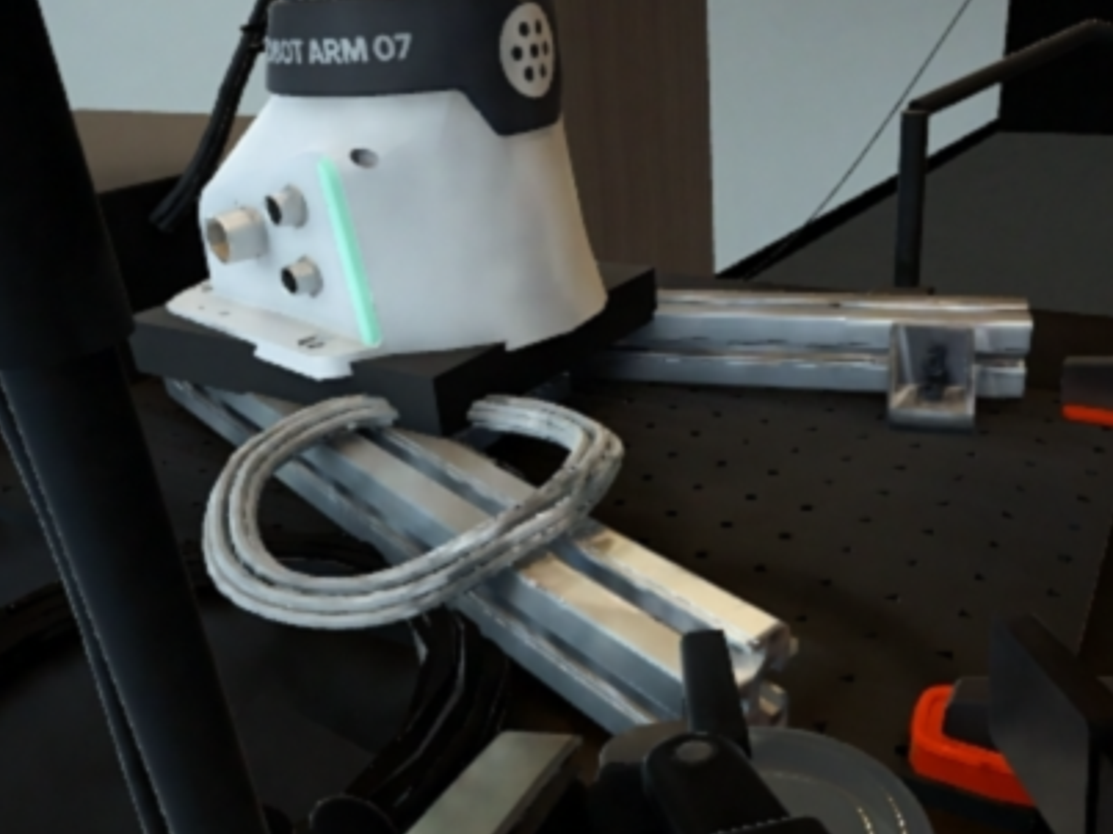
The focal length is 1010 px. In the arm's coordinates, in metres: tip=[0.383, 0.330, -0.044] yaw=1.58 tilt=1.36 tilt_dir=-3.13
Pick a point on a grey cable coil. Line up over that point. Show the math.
Grey cable coil: at (578, 479)
Where the gripper would land: (847, 829)
Gap right in the image ≈ -0.056 m
Gap up in the image ≈ 0.167 m
Image right, in the arm's axes = (cos(yaw), sin(yaw)) = (cos(1.58), sin(1.58)) = (-0.009, 1.000)
Image up, in the arm's axes = (-sin(yaw), cos(yaw)) = (-1.000, -0.009)
Move = gap right * image right + gap up * image up = -0.056 * (-0.009, 1.000) + 0.167 * (-1.000, -0.009) = (-0.166, -0.058) m
Goal = tip + move = (0.383, 0.330) + (-0.166, -0.058) = (0.217, 0.272) m
Distance to move = sqrt((-0.166)^2 + (-0.058)^2) = 0.176 m
Lined up before the move (within 0.02 m)? 0.176 >= 0.02, so no
